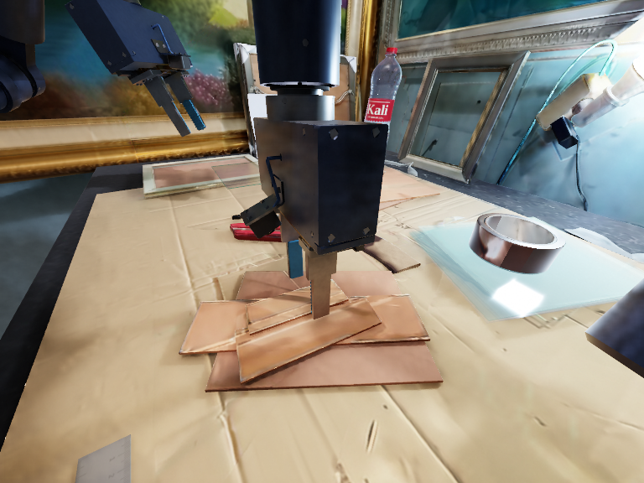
### Distance from the clear bottle @ <380, 80> to the light tan board @ <284, 308> (inches)? Round it.
30 inches

### What is the depth value of the translucent plastic sheet @ <581, 231> (inches)? Round it.
18 inches

### What's the depth of the clear bottle @ <380, 80> in this frame (inches)? Round it.
29 inches

### Range to the brown wooden board @ <210, 315> (inches)? Round it.
10 inches

### how far away is the reddish-brown board @ <314, 369> from the camera in this shot
In inches, please. Round it.
9 inches

### How far does the camera sit from the light tan board @ <284, 308> (inches)? Round it.
10 inches

### Is the spot at <112, 446> more remote from the camera than the glass pane @ <592, 281>? Answer yes or no.
no

### Need depth of the spot at <230, 353> from the camera. In inches, please. Round it.
9 inches

